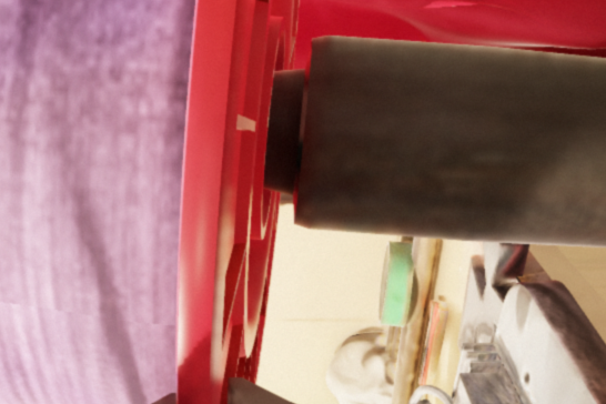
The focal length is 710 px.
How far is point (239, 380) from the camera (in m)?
0.114
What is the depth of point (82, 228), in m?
0.108
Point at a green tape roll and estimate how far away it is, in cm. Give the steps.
Position in the image: (391, 298)
Endpoints: (391, 326), (401, 241)
Apparent size = sqrt((401 - 391)^2 + (326 - 241)^2) = 86 px
Physical size: about 8.5 cm
Depth = focal length * physical size / apparent size = 710 * 8.5 / 86 = 70.2 cm
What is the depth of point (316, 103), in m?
0.157
